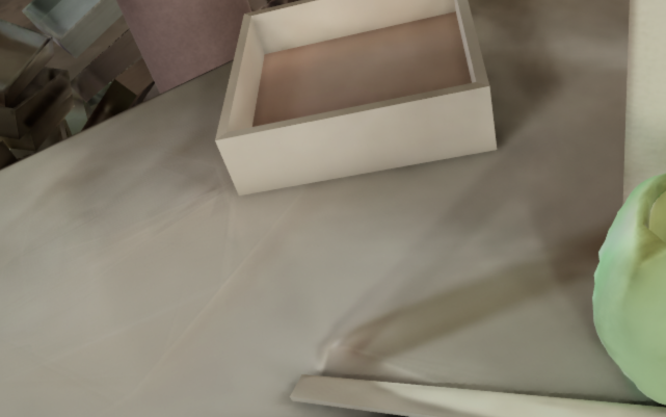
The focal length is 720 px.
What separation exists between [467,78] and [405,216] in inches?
5.82

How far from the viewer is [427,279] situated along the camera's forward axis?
463 millimetres

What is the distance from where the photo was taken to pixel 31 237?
0.602m

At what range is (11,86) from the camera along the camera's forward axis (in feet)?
4.667

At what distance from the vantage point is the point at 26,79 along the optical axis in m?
1.478

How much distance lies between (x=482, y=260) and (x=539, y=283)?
0.129 ft

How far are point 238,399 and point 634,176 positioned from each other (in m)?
0.255

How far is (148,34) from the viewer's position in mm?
882

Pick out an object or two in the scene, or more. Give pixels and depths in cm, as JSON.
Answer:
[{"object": "pale wooden square box", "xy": [401, 89], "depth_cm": 60.2}]

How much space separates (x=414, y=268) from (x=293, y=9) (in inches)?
12.39

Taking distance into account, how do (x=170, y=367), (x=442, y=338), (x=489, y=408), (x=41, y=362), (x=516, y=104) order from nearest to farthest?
(x=489, y=408), (x=442, y=338), (x=170, y=367), (x=41, y=362), (x=516, y=104)

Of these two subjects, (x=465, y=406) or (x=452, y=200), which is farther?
(x=452, y=200)

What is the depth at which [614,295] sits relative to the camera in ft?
1.088

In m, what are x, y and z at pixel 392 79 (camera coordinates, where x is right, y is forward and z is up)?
(0.050, 0.617, 0.109)

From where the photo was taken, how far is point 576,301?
16.71 inches

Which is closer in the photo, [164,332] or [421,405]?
[421,405]

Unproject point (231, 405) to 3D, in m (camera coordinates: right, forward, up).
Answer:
(-0.061, 0.426, -0.117)

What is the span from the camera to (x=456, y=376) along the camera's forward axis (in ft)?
1.329
